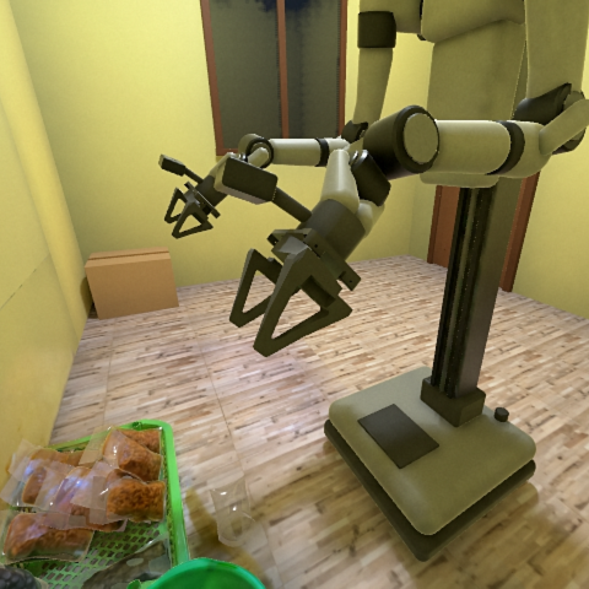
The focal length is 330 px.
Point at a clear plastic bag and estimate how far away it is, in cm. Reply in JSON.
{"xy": [236, 503], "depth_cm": 91.0}
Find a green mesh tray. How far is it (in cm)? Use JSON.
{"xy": [167, 470], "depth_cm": 97.6}
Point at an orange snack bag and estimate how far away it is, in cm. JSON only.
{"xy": [144, 495], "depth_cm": 87.5}
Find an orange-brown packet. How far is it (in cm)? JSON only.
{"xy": [4, 545], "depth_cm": 72.8}
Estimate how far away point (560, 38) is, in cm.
42.9
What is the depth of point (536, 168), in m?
0.437
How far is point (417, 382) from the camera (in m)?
1.193
